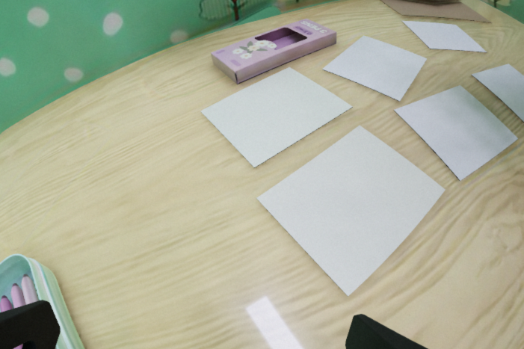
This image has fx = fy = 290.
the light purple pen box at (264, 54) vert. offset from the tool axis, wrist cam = Up by 11 centimetres
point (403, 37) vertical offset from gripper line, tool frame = Up by 16 centimetres
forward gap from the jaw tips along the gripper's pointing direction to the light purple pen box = 25 centimetres
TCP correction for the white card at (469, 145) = Right by 21 centimetres, up by 4 centimetres
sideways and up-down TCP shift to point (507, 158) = Right by 25 centimetres, up by 3 centimetres
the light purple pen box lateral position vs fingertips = Right by 4 centimetres
